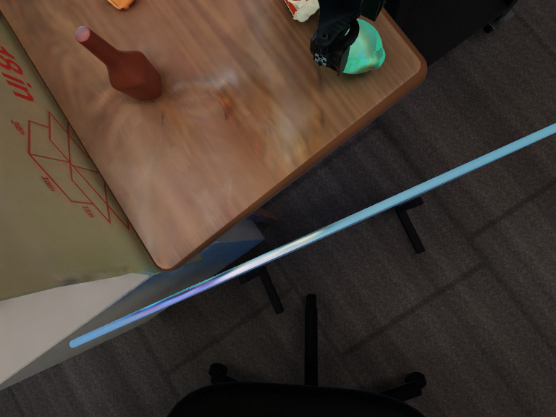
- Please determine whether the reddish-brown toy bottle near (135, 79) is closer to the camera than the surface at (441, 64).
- yes
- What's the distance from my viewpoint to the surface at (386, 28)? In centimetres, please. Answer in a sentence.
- Measured from the camera, the surface at (386, 28) is 35.4 cm away.
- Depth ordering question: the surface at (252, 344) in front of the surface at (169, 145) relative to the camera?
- no
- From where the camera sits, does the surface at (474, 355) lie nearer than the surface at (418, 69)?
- no
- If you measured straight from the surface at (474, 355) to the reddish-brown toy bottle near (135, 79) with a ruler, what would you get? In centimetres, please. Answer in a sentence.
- From the surface at (474, 355) to the reddish-brown toy bottle near (135, 79) it is 110.0 cm.
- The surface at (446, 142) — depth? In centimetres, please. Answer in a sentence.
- By my estimate, the surface at (446, 142) is 106.6 cm from the camera.
